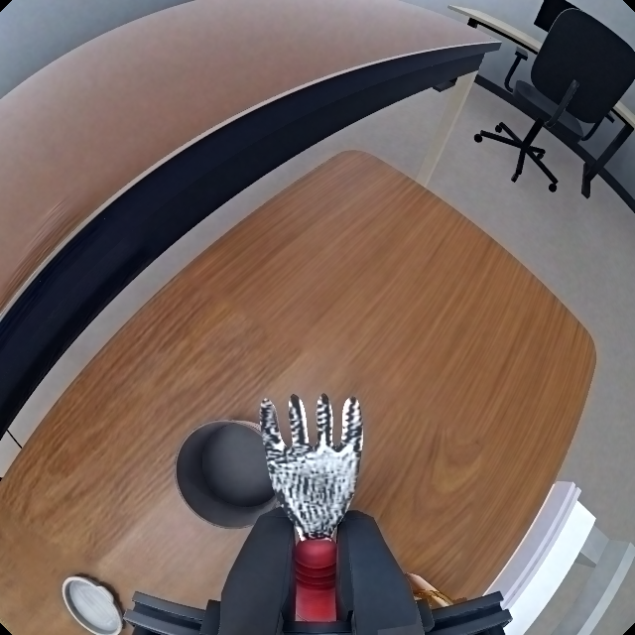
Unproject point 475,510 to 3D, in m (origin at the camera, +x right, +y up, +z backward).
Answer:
(0.125, -0.153, -0.183)

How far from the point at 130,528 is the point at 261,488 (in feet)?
0.38

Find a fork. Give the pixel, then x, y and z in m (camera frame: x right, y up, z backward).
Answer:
(310,487), at (-0.002, -0.046, -0.074)

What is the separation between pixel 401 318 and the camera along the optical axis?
0.786 feet

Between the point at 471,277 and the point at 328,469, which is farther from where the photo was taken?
the point at 471,277

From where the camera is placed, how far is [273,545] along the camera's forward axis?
2.59 inches

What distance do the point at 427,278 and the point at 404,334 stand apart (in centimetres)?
6.0

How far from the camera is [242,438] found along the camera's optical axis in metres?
0.20

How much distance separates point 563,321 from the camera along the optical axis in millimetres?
252

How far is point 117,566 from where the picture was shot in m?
0.14

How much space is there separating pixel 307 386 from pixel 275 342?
0.04 metres

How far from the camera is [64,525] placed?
150 millimetres

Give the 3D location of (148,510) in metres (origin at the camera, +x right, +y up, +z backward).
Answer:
(-0.126, -0.144, -0.169)

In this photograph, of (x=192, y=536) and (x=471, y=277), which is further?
(x=471, y=277)

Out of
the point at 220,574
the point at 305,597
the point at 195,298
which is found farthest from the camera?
the point at 195,298

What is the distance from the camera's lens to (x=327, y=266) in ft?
0.83

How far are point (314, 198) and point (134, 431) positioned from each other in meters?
0.26

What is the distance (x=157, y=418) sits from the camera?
0.20 metres
